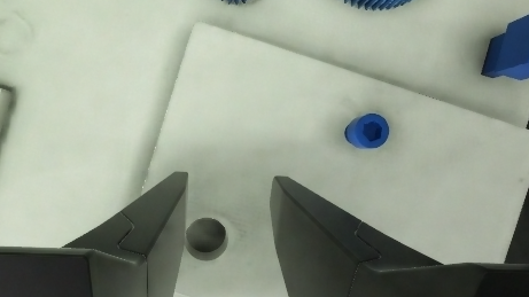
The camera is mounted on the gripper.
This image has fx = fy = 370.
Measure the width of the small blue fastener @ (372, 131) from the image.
That'd be about 0.5 in.
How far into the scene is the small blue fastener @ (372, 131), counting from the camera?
Roughly 5.5 in from the viewpoint.
